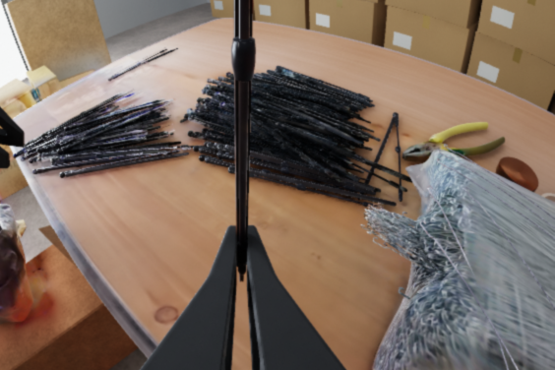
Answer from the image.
The thin black rods at (148, 137), relative to the gripper: left side or right side? -> left
In the direction the gripper is pointing, how far off is the thin black rods at (148, 137)? -> 28.4 cm
